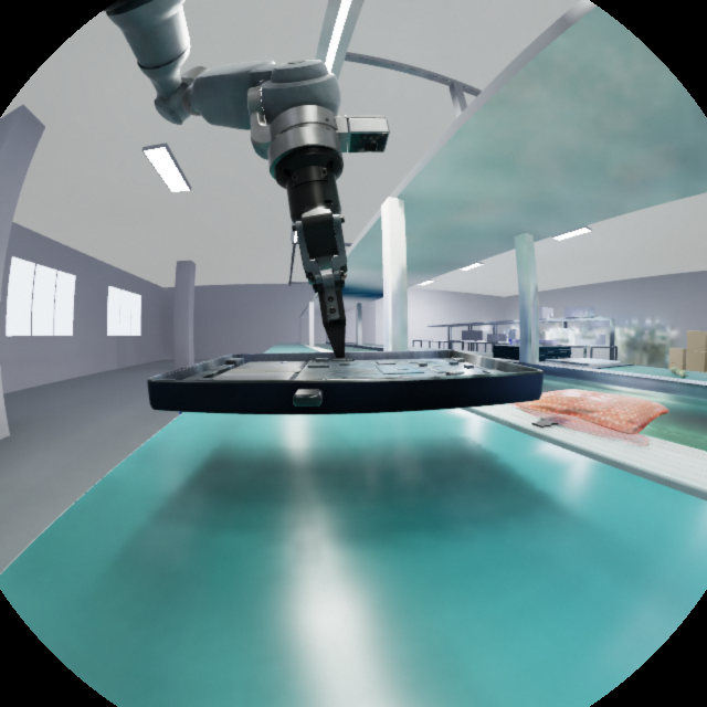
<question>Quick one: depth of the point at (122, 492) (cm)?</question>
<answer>12.6</answer>
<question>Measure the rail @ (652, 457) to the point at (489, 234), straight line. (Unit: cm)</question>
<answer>98.8</answer>
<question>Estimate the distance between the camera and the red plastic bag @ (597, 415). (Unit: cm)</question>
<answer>22.0</answer>
